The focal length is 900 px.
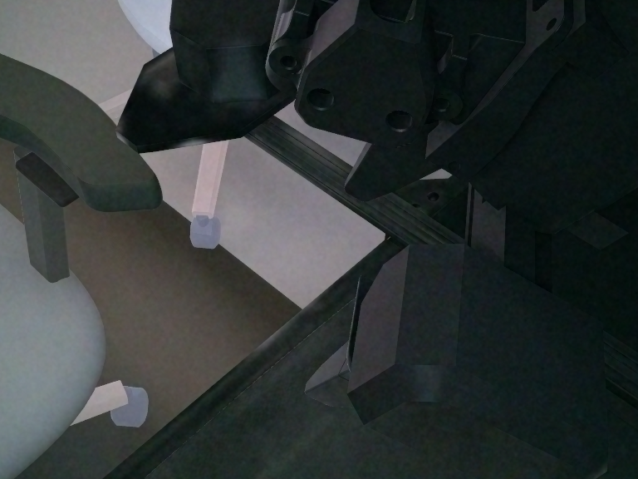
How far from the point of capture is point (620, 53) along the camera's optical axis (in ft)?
0.653

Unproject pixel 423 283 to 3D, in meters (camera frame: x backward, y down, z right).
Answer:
(-0.204, 0.010, 0.024)

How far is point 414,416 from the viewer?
196 mm

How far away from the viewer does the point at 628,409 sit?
0.541m

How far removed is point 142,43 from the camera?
2.025 m

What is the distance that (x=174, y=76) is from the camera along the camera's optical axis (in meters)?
0.713

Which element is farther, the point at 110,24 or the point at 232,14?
the point at 110,24

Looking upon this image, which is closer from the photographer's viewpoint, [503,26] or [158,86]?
[503,26]

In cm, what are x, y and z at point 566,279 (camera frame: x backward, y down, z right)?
(-60.5, 2.7, 16.5)

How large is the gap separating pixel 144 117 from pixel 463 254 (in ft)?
1.684

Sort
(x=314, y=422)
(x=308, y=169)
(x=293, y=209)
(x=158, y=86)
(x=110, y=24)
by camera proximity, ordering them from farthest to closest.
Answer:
(x=110, y=24) → (x=293, y=209) → (x=158, y=86) → (x=308, y=169) → (x=314, y=422)

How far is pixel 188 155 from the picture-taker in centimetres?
178.4

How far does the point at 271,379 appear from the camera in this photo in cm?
56.0

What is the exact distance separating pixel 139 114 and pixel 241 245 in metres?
0.948

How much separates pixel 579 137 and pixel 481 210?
39 mm

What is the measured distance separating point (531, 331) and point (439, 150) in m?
0.049

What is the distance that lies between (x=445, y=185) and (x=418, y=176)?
0.330 metres

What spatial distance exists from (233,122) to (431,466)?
29.7 cm

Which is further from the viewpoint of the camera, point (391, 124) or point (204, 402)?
point (204, 402)

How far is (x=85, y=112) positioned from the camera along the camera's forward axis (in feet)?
2.776

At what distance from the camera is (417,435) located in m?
0.202

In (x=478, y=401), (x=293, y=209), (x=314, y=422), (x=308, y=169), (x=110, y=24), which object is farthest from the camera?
(x=110, y=24)

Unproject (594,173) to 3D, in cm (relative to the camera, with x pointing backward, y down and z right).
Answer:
(-22.1, -1.6, 6.7)
